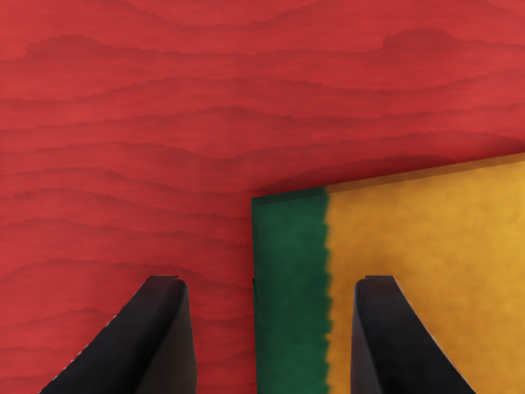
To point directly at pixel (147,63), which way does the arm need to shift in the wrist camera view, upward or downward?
Up
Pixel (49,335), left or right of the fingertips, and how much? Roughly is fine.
Left: 5 cm
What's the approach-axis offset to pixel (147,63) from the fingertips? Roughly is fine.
3 cm
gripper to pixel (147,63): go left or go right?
Left
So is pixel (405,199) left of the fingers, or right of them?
Right
